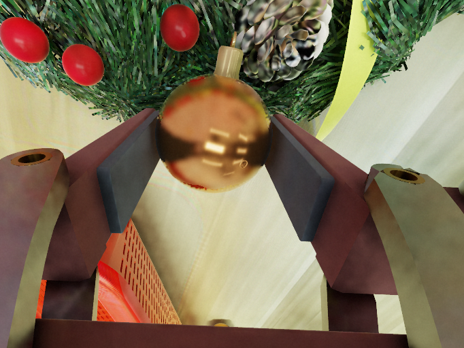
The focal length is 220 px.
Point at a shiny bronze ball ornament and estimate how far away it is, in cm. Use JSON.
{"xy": [213, 144], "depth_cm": 7.3}
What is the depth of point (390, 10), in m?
0.083
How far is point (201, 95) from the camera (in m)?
0.074
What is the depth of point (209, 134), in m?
0.072
